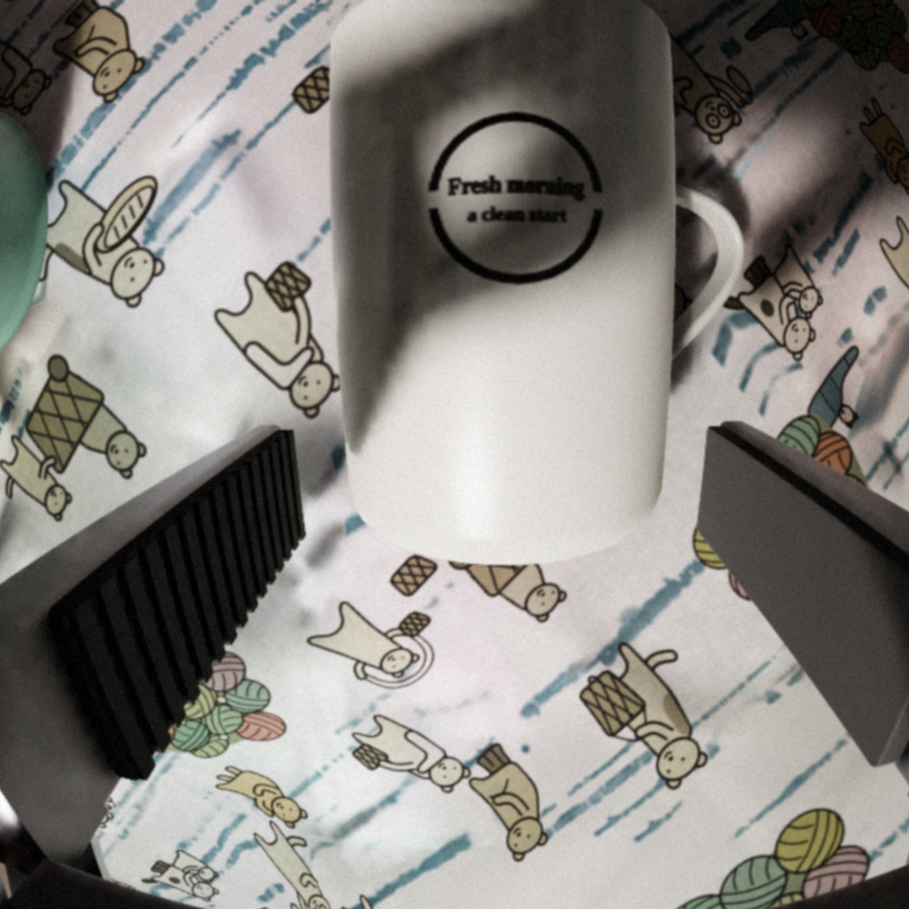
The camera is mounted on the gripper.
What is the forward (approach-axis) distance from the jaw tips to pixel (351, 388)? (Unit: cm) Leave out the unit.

0.7

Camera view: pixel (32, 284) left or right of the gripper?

left

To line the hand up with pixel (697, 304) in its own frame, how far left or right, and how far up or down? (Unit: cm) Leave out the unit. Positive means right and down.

[5.7, -3.1]

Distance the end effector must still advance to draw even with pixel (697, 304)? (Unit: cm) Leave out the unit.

5.3

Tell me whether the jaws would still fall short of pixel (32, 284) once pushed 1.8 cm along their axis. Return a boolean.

true

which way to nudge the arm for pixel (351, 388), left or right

left

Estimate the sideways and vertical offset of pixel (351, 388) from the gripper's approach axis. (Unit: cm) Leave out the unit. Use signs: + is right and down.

[-3.0, -1.3]

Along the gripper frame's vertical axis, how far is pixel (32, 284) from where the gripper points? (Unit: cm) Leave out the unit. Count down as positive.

-4.8

